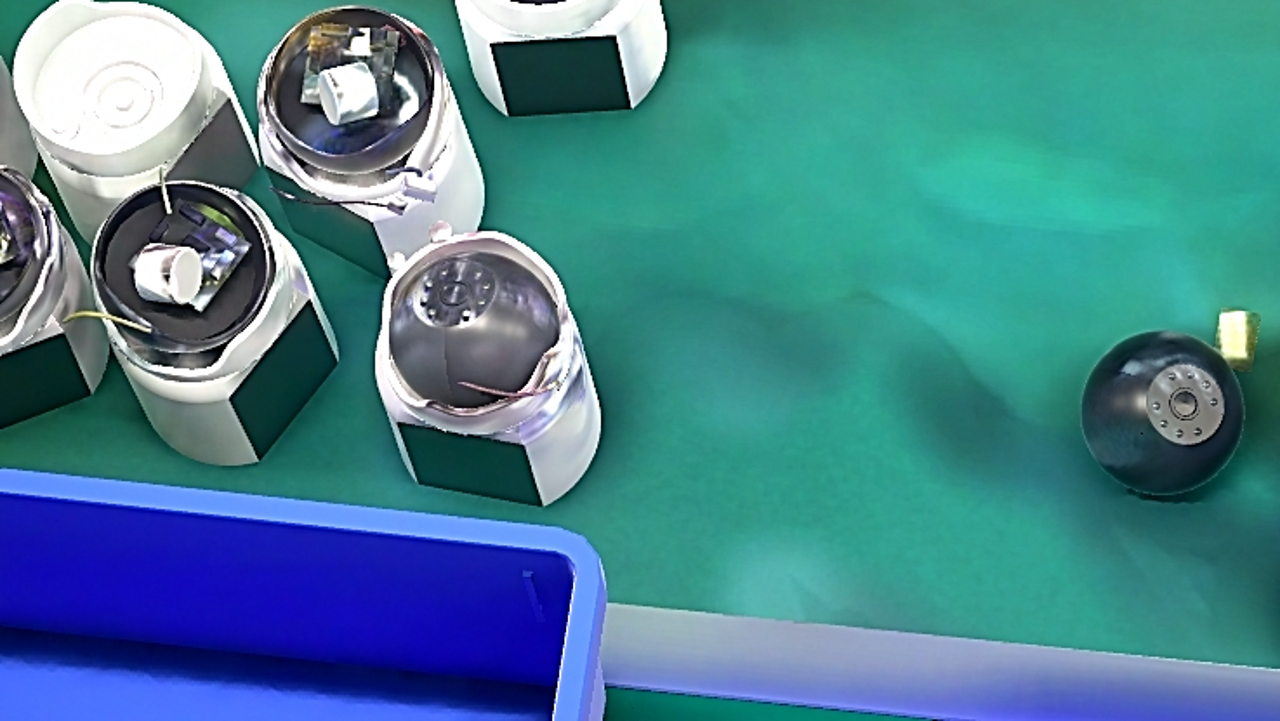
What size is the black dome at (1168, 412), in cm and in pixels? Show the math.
Real span ~ 7.4 cm
Opposite edges: (1080, 412), (1245, 412)
Span in the image = 1245 - 1080 = 165 px
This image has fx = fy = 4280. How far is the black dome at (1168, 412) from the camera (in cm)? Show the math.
Depth = focal length * real span / span in the image = 4280 * 7.4 / 165 = 192.0 cm
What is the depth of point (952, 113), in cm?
202.0
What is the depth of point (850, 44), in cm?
203.6
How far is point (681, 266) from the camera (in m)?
1.992
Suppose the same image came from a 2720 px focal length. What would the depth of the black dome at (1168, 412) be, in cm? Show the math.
Depth = focal length * real span / span in the image = 2720 * 7.4 / 165 = 122.0 cm
